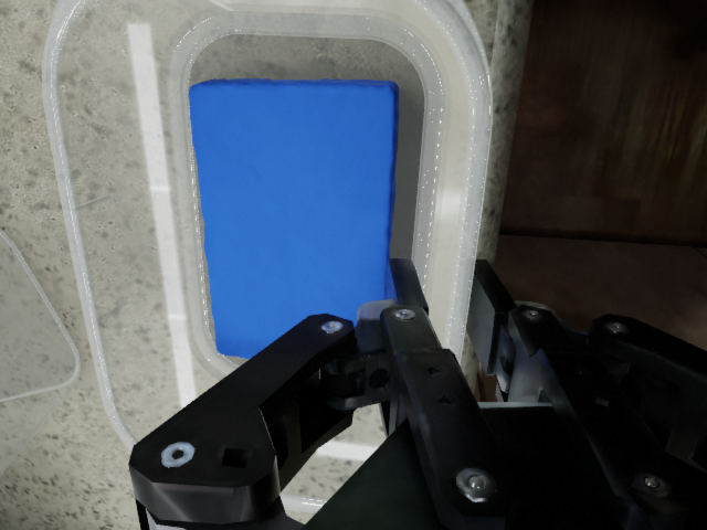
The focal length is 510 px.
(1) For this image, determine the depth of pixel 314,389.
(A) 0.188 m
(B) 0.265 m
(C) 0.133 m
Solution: C
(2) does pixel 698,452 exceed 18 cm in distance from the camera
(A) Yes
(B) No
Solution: B
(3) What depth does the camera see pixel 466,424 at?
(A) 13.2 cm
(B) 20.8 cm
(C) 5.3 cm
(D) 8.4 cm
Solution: D
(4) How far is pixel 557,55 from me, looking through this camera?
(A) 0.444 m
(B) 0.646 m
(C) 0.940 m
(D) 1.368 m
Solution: C
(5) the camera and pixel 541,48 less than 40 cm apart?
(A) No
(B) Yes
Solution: A
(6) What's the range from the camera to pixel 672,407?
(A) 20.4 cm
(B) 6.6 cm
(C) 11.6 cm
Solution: C
